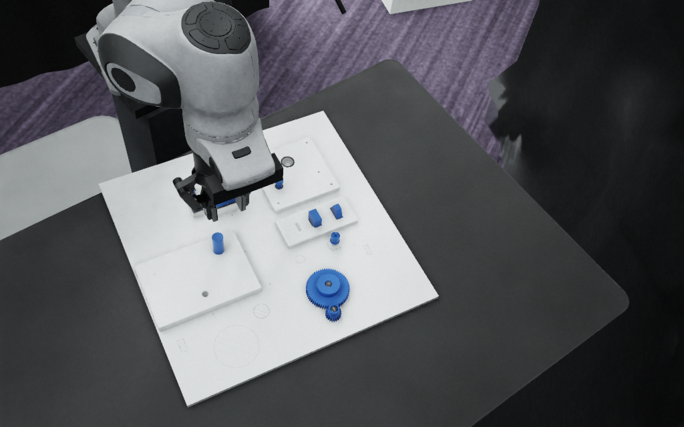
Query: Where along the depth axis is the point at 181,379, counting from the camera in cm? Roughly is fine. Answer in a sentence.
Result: Relative to the camera, the point at 181,379 sits at a depth of 97cm.
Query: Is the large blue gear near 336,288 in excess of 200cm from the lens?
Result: No
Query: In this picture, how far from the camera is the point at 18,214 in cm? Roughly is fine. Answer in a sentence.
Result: The distance from the camera to the point at 18,214 is 169cm.
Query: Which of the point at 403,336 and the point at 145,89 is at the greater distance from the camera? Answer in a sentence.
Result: For the point at 403,336 versus the point at 145,89, the deeper object is the point at 403,336.
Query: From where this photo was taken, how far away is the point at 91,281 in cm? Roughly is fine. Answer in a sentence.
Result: Along the camera's viewing axis, the point at 91,281 is 105cm out.
